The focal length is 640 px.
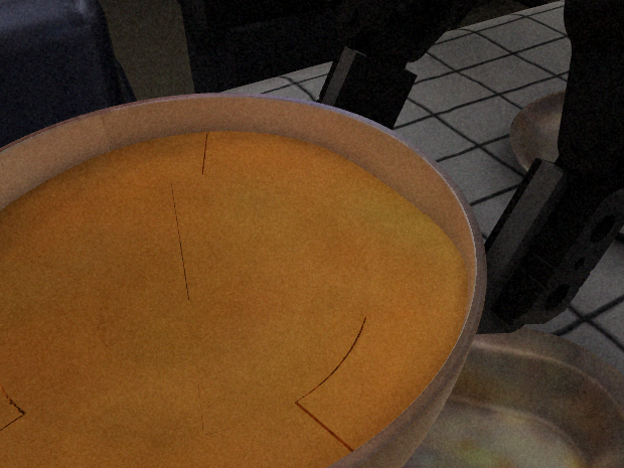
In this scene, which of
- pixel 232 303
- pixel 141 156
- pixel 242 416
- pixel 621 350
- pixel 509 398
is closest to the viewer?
pixel 242 416

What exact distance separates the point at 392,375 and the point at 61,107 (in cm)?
45.6

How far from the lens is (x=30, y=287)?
0.444ft

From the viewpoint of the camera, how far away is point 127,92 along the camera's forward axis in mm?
591

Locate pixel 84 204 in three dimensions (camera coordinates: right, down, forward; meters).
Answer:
(-0.055, -0.007, 0.152)

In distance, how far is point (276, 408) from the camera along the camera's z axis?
0.346 feet

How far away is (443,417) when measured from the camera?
0.203 m

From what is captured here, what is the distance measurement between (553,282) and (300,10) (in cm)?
42.2

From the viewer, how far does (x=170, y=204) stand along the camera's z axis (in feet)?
0.500

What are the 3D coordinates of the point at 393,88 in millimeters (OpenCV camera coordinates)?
(22, -39, 171)

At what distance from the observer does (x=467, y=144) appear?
13.17 inches

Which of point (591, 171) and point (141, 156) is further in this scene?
point (141, 156)

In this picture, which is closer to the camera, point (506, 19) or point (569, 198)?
point (569, 198)

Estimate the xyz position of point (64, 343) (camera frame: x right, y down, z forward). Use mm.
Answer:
(-48, 21, 123)

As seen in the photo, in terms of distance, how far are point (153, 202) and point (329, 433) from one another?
0.078 m

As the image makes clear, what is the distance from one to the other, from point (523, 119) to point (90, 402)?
0.282 meters

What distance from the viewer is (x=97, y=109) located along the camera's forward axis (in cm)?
51.1

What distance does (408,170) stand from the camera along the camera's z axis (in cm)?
14.6

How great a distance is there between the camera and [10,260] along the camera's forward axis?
140 mm

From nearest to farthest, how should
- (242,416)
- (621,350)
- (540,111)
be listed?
(242,416) < (621,350) < (540,111)

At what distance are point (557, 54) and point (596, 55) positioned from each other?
1.099ft

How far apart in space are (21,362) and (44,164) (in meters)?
0.058

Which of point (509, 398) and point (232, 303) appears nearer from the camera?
point (232, 303)
